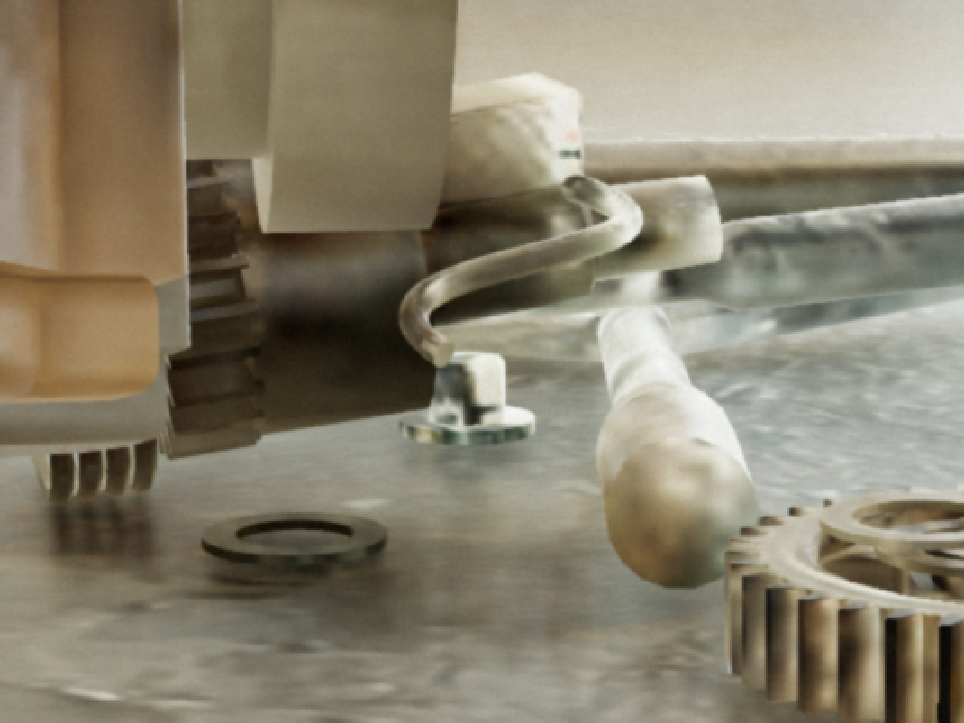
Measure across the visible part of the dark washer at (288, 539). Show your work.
True size ≈ 2.2 cm
Endpoints: (201, 539), (387, 539)
Apparent size = 387 − 201 = 186 px
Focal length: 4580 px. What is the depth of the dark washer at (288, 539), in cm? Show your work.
Depth = focal length × true size / apparent size = 4580 × 2.2 / 186 = 54.2 cm
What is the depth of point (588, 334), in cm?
64.7
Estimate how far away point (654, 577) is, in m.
0.512
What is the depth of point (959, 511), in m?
0.483
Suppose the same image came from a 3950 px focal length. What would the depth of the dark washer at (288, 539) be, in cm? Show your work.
Depth = focal length × true size / apparent size = 3950 × 2.2 / 186 = 46.7 cm
